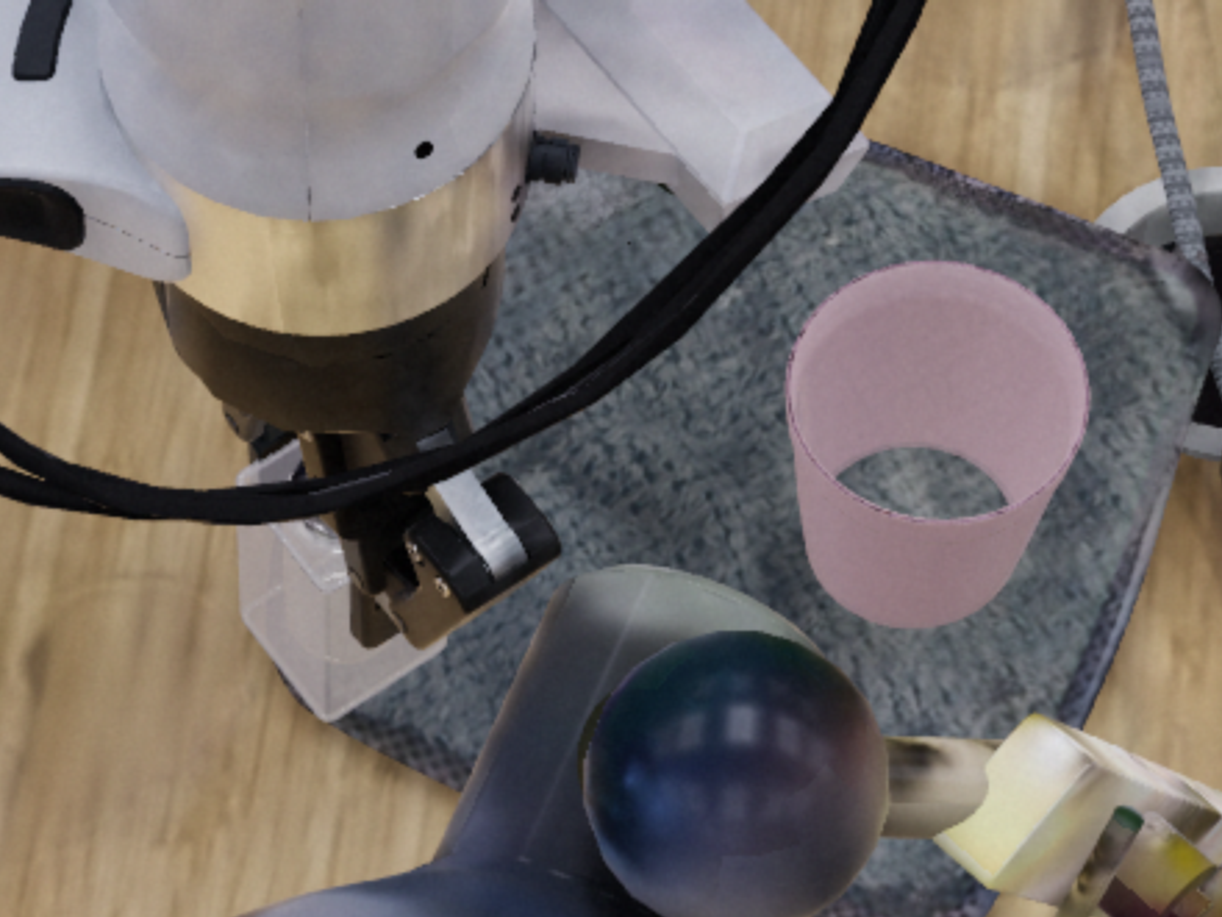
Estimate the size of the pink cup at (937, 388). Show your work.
True size ~ 9.4 cm
Edges: (937, 261), (937, 625)
Size in the image = 625 - 261 = 364 px
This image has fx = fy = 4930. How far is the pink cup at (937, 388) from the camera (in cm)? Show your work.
Depth = focal length * true size / size in the image = 4930 * 9.4 / 364 = 127.3 cm
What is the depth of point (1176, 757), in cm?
127.6
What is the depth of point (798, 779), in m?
0.743
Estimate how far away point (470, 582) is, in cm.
108.8
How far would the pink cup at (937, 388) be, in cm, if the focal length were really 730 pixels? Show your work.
Depth = focal length * true size / size in the image = 730 * 9.4 / 364 = 18.9 cm
